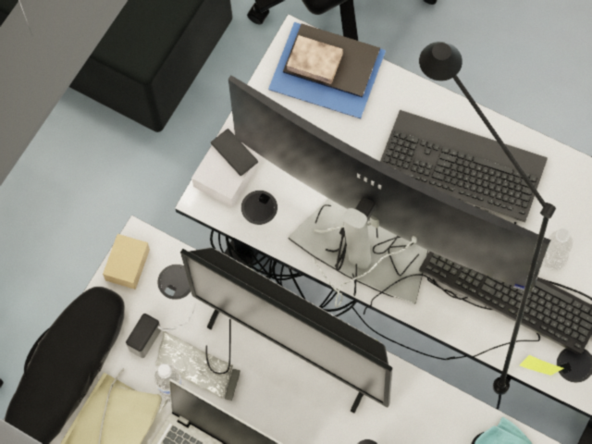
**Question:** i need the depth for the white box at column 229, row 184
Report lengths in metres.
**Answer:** ~4.58 meters

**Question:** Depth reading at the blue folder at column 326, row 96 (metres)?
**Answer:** ~4.71 meters

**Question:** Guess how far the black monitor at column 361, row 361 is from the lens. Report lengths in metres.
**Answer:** ~4.17 meters

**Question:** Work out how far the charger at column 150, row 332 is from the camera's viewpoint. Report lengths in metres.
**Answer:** ~4.45 meters

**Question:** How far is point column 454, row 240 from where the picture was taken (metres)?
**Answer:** ~4.24 meters

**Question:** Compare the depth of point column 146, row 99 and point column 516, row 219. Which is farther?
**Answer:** Point column 146, row 99

